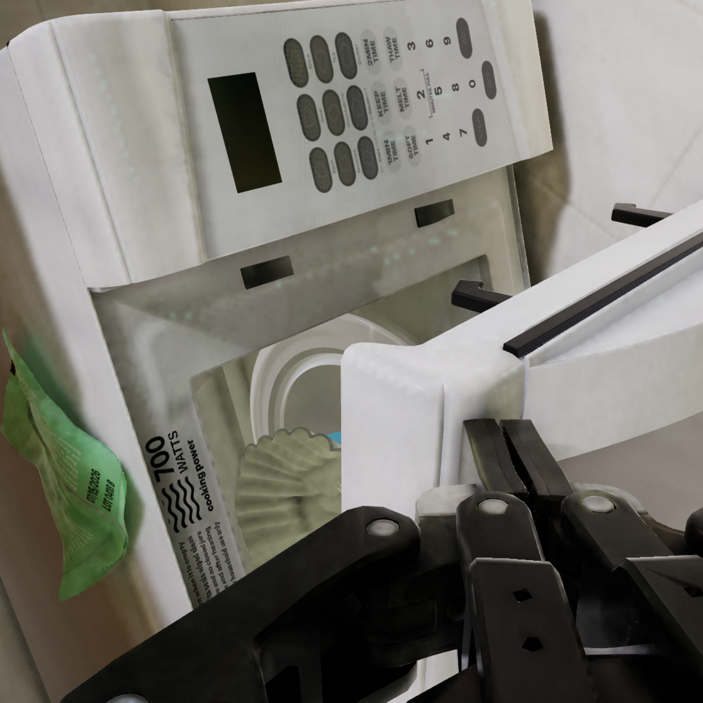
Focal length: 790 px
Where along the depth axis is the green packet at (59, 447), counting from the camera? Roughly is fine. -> Around 30 centimeters.
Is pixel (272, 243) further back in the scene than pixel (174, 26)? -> Yes.
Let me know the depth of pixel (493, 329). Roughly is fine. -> Around 19 centimeters.
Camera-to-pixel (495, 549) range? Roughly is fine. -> Around 11 centimeters.
